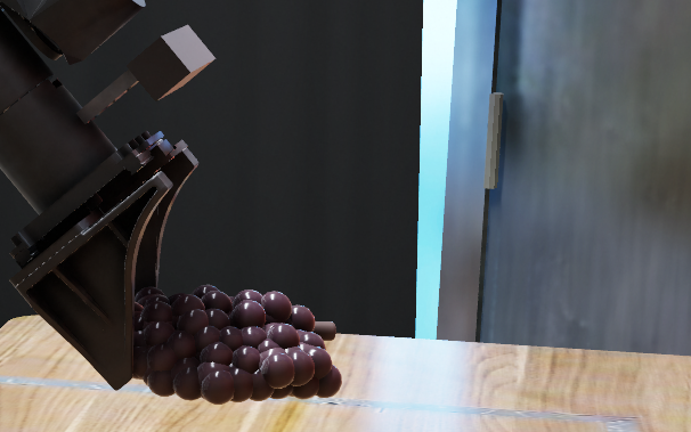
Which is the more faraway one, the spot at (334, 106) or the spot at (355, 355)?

spot at (334, 106)

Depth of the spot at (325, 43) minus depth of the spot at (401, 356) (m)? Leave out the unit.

1.16

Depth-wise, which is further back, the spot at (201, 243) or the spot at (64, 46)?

spot at (201, 243)

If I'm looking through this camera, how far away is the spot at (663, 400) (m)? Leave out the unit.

1.61

